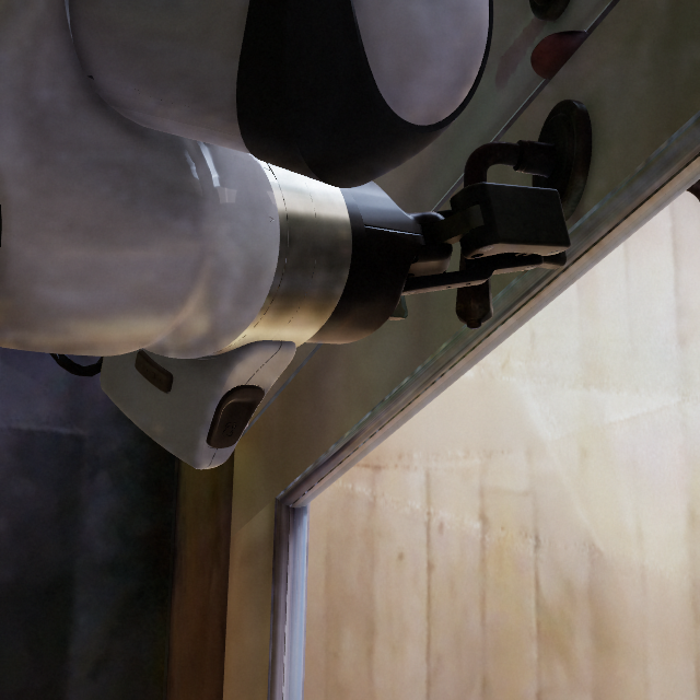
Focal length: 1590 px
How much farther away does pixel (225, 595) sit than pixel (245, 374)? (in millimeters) 1064 mm.
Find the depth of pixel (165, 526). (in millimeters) 1711 mm.
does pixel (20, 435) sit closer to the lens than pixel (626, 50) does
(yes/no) No.
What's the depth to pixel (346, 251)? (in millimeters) 608 mm.
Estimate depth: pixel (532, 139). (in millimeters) 929 mm.
